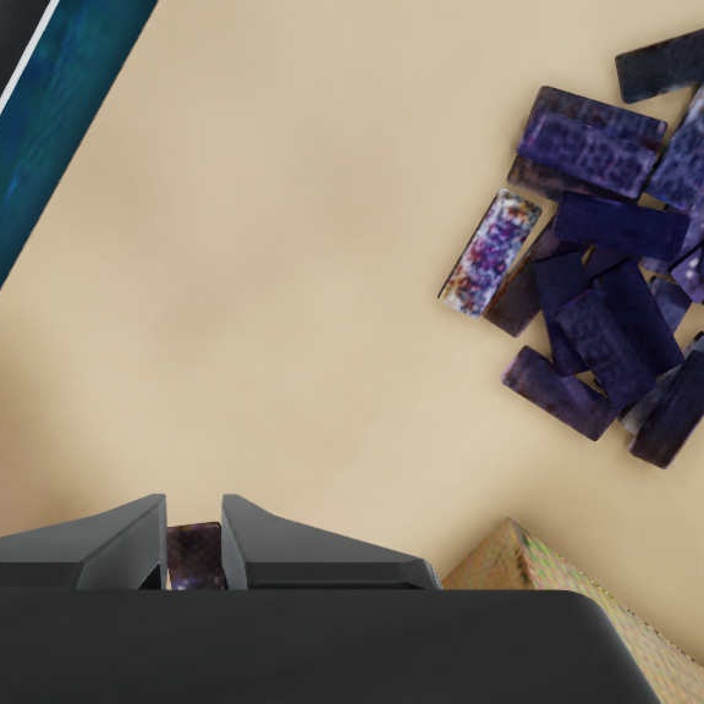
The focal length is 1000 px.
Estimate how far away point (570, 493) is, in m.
0.240
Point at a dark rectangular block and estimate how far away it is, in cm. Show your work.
Location: (588, 419)
Opposite edges: (510, 361), (609, 425)
Span in the image = sqrt((609 - 510)**2 + (425 - 361)**2) = 118 px
Physical span ~ 2.8 cm
Depth = focal length * physical span / span in the image = 1000 * 2.8 / 118 = 23.7 cm
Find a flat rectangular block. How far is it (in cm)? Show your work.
Location: (476, 262)
Opposite edges: (457, 309), (522, 198)
Span in the image = sqrt((522 - 457)**2 + (309 - 198)**2) = 129 px
Physical span ~ 2.8 cm
Depth = focal length * physical span / span in the image = 1000 * 2.8 / 129 = 21.7 cm
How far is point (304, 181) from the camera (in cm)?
21.5
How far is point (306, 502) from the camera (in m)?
0.241
